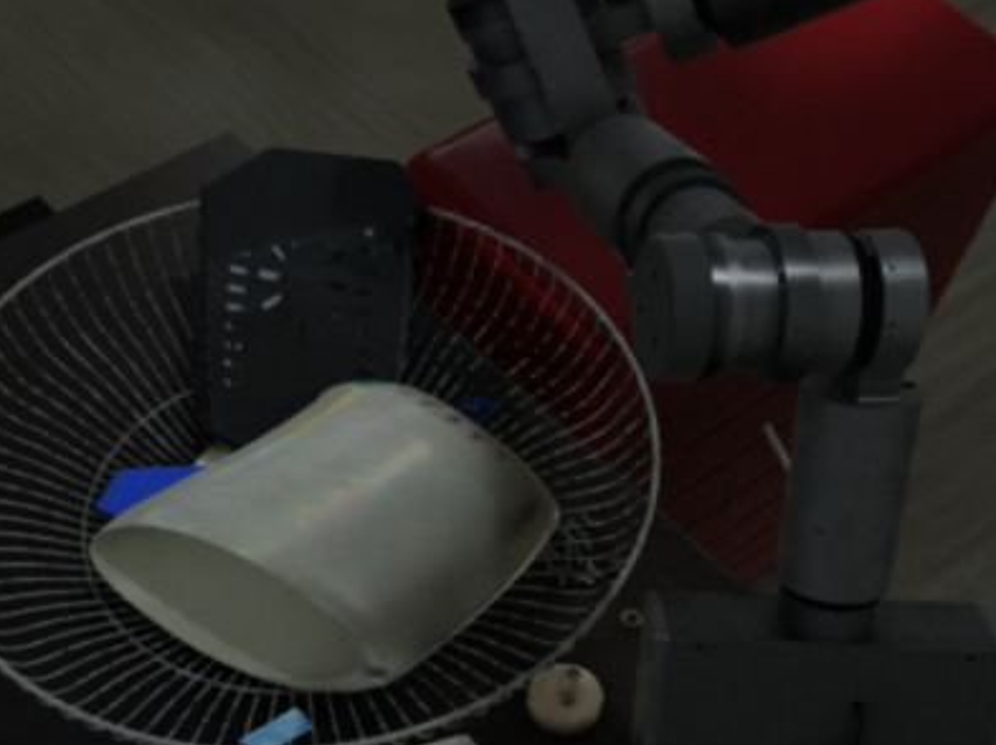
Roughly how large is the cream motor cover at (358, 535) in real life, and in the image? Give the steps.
True size ≈ 21.1 cm
Edge pixels: (183, 640), (506, 447)
Size in the image = √((506 − 183)² + (640 − 447)²) = 376 px
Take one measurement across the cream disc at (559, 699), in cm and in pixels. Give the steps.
True size ≈ 4.1 cm
Edge pixels: (527, 699), (603, 699)
Size in the image = 603 − 527 = 76 px
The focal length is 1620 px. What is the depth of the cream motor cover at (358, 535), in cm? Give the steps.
Distance from the camera = focal length × true size ÷ size in the image = 1620 × 21.1 ÷ 376 = 90.9 cm
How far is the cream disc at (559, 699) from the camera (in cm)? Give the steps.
Distance from the camera = focal length × true size ÷ size in the image = 1620 × 4.1 ÷ 76 = 87.4 cm
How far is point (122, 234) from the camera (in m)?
1.155
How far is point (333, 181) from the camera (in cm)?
102.7
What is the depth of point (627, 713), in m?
0.900
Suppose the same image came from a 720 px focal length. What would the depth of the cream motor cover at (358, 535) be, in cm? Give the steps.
Distance from the camera = focal length × true size ÷ size in the image = 720 × 21.1 ÷ 376 = 40.4 cm
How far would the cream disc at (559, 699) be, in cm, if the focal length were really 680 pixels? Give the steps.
Distance from the camera = focal length × true size ÷ size in the image = 680 × 4.1 ÷ 76 = 36.7 cm
